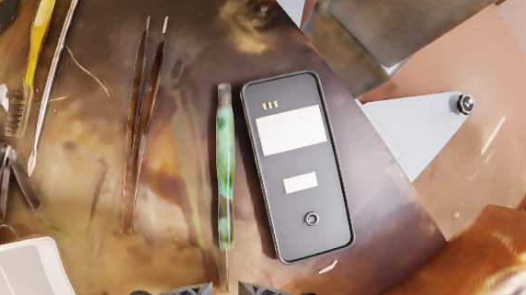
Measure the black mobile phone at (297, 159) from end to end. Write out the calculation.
Actual span ≈ 11.6 cm
Opposite edges: (278, 75), (319, 257)
Span in pixels = √((319 - 278)² + (257 - 75)²) = 187 px
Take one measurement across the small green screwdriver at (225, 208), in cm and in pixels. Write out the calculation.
Actual span ≈ 12.2 cm
Opposite edges: (225, 82), (225, 279)
Span in pixels = 279 - 82 = 197 px
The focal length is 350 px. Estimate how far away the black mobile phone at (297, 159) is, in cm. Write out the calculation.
Depth = focal length × actual span / span in pixels = 350 × 11.6 / 187 = 21.7 cm
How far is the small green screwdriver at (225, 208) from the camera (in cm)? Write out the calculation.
Depth = focal length × actual span / span in pixels = 350 × 12.2 / 197 = 21.7 cm
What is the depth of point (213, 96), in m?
0.220
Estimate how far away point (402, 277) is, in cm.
20.4
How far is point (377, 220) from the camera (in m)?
0.209
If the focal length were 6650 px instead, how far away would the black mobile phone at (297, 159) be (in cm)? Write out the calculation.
Depth = focal length × actual span / span in pixels = 6650 × 11.6 / 187 = 412.5 cm
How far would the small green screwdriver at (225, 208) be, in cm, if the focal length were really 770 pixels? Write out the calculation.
Depth = focal length × actual span / span in pixels = 770 × 12.2 / 197 = 47.7 cm
